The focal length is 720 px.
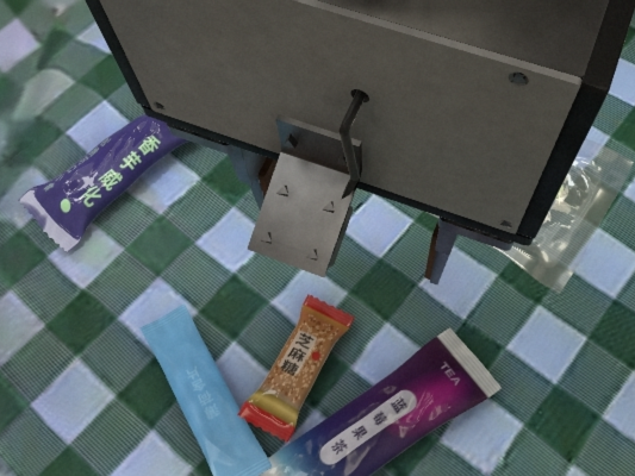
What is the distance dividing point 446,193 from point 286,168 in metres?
0.05

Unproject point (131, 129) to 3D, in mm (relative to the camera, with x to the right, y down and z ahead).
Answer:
(-105, -62, 410)

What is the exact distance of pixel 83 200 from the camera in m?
0.39

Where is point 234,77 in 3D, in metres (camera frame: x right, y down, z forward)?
(-0.024, -0.046, 0.208)

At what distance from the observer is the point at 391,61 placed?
0.17m

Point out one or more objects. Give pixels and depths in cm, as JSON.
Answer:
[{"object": "purple wrapped bar", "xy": [82, 190], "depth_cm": 39.5}, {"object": "light blue stick sachet", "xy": [190, 377], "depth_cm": 35.4}]

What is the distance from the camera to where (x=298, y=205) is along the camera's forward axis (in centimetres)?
22.9

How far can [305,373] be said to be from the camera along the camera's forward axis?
0.35 meters

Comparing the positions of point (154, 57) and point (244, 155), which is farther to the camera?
point (244, 155)

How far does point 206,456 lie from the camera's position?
0.33m

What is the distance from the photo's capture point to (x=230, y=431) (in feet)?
1.11

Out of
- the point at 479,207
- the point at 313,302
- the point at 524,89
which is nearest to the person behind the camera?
the point at 524,89

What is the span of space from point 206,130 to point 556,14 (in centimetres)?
12.7

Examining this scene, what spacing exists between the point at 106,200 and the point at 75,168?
25 millimetres

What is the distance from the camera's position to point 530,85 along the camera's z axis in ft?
0.52

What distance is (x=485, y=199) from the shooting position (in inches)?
8.27

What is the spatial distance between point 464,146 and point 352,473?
0.19m

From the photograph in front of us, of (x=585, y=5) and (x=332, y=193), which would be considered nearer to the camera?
(x=585, y=5)
